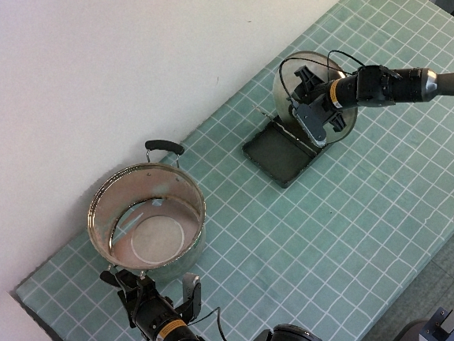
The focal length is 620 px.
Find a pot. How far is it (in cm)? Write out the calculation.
Location: (143, 247)
Endpoints: (133, 165), (163, 283)
Size in pixels = sqrt((163 - 133)^2 + (283 - 165)^2) = 122 px
True size ≈ 24.3 cm
Depth = focal length * true size / size in pixels = 620 * 24.3 / 122 = 123.5 cm
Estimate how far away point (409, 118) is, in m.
1.458
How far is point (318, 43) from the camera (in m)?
1.562
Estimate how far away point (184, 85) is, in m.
1.302
